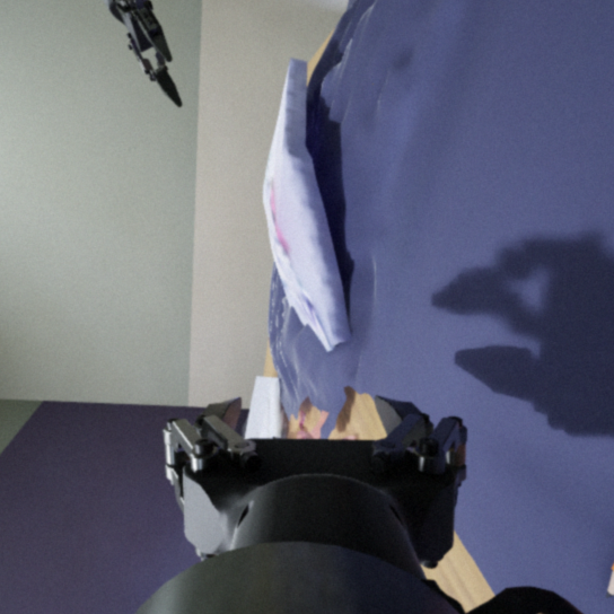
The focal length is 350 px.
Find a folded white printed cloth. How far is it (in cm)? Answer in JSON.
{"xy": [288, 180], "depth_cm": 38.5}
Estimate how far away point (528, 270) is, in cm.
18.9
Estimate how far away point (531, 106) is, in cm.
19.6
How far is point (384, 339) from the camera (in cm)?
35.1
